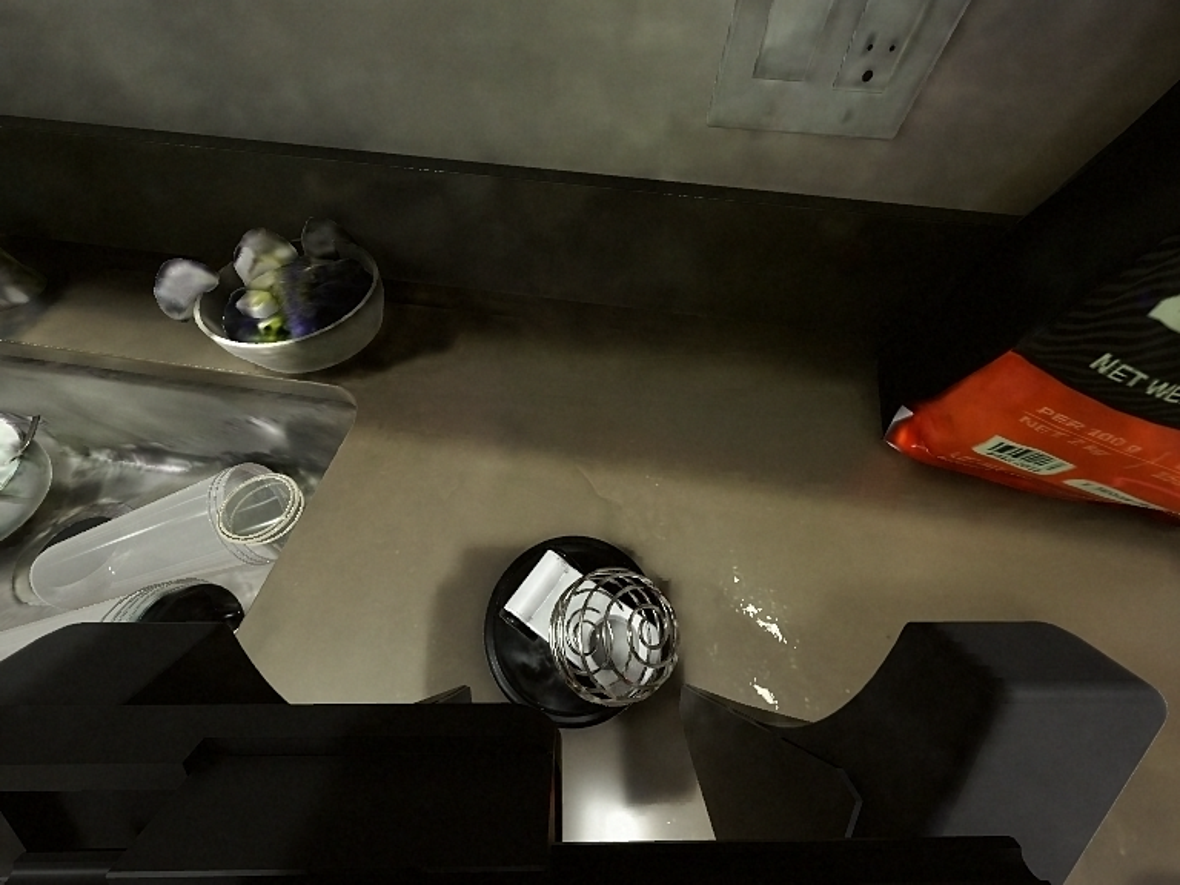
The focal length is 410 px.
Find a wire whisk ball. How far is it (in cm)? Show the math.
Pixel: (552, 643)
Edges: (556, 666), (672, 607)
Size in pixels = √((672 - 556)² + (666 - 607)²) = 130 px
Actual size ≈ 5.0 cm
Distance from the camera = focal length · actual size / size in pixels = 410 · 5.0 / 130 = 15.8 cm
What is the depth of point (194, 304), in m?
0.308
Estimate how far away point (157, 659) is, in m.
0.042
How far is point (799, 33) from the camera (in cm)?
22.6
